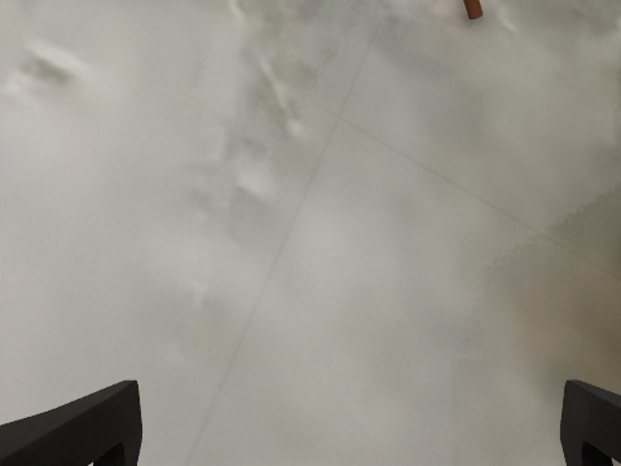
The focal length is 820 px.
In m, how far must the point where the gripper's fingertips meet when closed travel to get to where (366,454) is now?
0.82

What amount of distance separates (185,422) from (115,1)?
0.54 meters

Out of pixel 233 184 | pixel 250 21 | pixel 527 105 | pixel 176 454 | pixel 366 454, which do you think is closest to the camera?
pixel 176 454

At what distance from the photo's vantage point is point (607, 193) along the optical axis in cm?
127.1

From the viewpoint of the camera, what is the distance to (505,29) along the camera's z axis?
52.12 inches

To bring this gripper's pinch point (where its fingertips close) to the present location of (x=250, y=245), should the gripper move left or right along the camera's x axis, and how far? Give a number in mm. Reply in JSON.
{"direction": "left", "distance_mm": 82}

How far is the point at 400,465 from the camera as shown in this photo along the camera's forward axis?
97.4 centimetres

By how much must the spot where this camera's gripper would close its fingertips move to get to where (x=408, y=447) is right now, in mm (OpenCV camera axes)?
(109, 220, 811)

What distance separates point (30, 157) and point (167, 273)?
20.4 centimetres

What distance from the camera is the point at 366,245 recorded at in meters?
1.07

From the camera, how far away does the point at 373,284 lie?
3.456 ft

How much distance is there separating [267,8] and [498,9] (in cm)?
41.1

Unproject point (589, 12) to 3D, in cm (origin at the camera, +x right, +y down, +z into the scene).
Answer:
(48.4, -38.3, 142.0)

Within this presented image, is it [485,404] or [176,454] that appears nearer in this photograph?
[176,454]

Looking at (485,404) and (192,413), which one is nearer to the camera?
(192,413)

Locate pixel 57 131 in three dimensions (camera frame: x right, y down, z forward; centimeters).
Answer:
(-29.6, -11.9, 97.2)

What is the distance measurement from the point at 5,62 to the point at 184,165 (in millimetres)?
238

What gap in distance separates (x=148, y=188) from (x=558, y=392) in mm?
600

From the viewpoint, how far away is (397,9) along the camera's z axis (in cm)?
125.1

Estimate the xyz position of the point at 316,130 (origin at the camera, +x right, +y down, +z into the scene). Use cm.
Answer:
(0.8, -13.9, 111.1)

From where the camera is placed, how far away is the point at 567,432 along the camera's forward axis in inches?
6.69

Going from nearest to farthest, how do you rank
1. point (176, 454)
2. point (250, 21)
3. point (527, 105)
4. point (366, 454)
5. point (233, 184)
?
point (176, 454)
point (366, 454)
point (233, 184)
point (250, 21)
point (527, 105)

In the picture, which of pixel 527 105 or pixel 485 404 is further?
pixel 527 105

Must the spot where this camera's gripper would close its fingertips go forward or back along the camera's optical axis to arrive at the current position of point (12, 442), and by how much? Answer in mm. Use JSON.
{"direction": "back", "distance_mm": 56}

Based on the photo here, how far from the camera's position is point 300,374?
0.97 m

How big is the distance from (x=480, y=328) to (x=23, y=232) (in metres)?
0.58

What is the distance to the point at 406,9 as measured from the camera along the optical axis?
1.26 m
